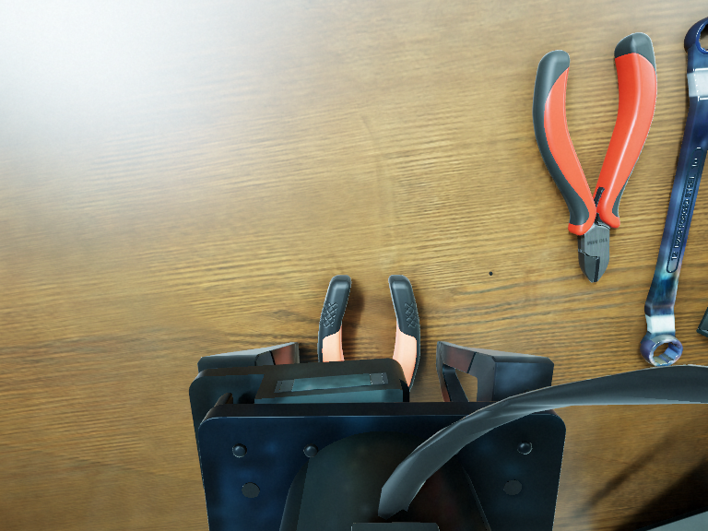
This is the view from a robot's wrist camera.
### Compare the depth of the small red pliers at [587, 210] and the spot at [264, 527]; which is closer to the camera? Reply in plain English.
Of the small red pliers at [587, 210] and the spot at [264, 527], the lower depth value goes to the spot at [264, 527].

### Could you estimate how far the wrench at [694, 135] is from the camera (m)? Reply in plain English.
Looking through the camera, the wrench at [694, 135] is about 0.167 m away.

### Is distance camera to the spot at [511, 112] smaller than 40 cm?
yes

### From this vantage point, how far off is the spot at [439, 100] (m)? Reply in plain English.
From the lens, the spot at [439, 100] is about 0.171 m away.

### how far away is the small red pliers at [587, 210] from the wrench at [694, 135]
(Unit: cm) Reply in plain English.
As the crow flies, the wrench at [694, 135] to the small red pliers at [587, 210] is 5.5 cm.

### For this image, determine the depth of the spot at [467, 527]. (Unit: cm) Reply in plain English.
The spot at [467, 527] appears at a camera distance of 7.8 cm.

